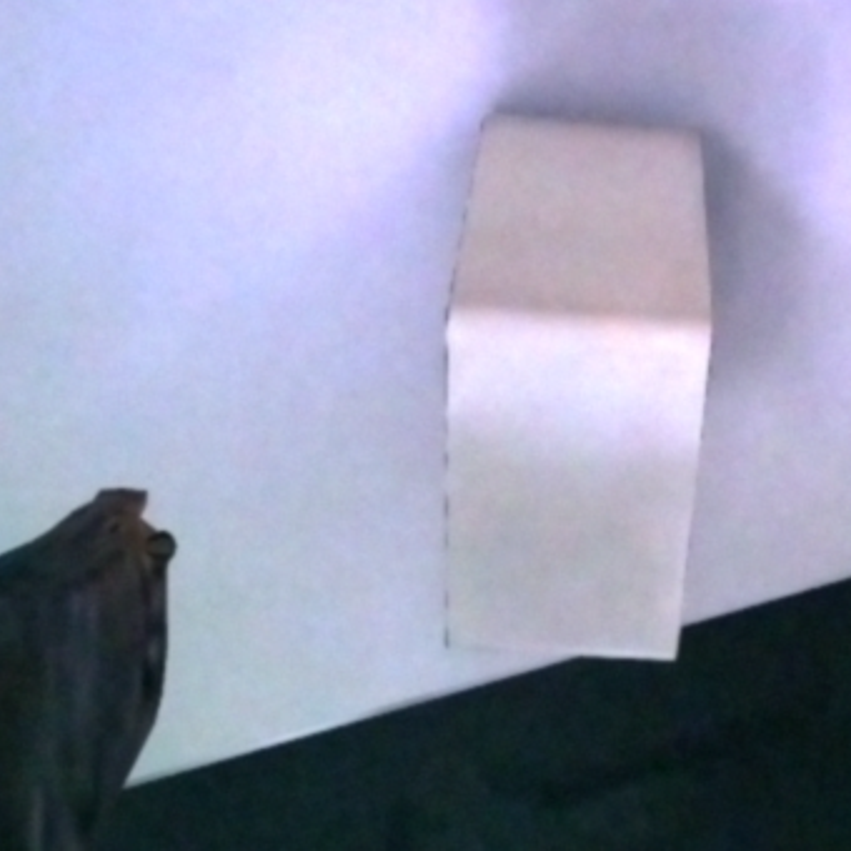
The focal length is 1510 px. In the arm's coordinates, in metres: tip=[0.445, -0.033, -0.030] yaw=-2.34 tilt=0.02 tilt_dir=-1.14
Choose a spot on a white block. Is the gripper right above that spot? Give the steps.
White block: at (526, 371)
Where the gripper would land: (573, 338)
Gap right in the picture ≈ -0.004 m
Gap up in the picture ≈ -0.003 m
Picture right, in the arm's axes = (cos(yaw), sin(yaw)) = (cos(-2.34), sin(-2.34)) = (-0.696, -0.718)
Picture up, in the arm's axes = (-sin(yaw), cos(yaw)) = (0.718, -0.696)
Move = gap right * picture right + gap up * picture up = -0.004 * (-0.696, -0.718) + (-0.003) * (0.718, -0.696) = (0.001, 0.005) m
Goal = tip + move = (0.445, -0.033) + (0.001, 0.005) = (0.446, -0.028) m
Distance to move = sqrt(0.001^2 + 0.005^2) = 0.005 m
Lined up (within 0.02 m)? 0.005 < 0.02, so yes
